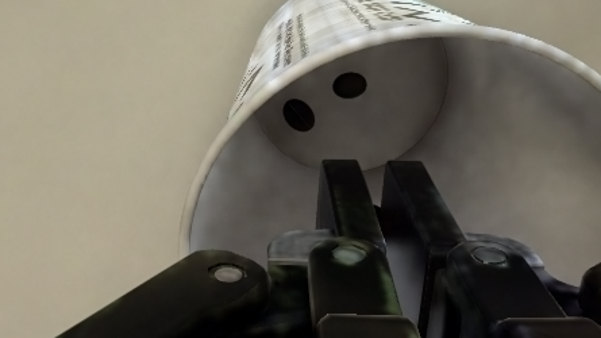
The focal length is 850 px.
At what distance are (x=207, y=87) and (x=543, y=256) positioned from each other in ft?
0.371

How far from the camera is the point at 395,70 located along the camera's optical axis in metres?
0.251

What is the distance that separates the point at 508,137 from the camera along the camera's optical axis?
21.7 centimetres

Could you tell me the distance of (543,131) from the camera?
0.646 ft

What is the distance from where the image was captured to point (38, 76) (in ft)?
0.823

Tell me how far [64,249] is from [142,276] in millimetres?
28

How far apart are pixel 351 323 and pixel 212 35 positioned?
0.163 m

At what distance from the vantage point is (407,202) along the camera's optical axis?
0.493 ft

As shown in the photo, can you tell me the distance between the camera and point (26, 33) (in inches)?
9.66

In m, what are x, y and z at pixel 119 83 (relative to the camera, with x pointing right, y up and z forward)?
(-0.055, 0.026, 0.254)

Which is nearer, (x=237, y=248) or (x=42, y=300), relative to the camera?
(x=237, y=248)

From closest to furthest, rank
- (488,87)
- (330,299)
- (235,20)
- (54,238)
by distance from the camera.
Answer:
(330,299) → (488,87) → (235,20) → (54,238)

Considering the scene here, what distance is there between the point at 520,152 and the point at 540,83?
0.102 ft

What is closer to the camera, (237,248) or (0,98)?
(237,248)

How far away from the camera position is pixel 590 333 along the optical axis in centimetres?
10.3

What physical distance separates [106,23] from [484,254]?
0.156 meters

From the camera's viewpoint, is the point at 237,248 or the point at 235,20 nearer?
the point at 237,248

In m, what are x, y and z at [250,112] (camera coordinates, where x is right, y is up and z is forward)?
(-0.008, 0.009, 0.142)

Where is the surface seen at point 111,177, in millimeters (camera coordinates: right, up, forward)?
(-60, -3, 266)

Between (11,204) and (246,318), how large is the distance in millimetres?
175

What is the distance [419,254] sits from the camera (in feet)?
0.461

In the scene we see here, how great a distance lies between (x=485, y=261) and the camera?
0.126 metres

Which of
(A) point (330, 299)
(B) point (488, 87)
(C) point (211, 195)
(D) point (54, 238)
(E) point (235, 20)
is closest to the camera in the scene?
(A) point (330, 299)
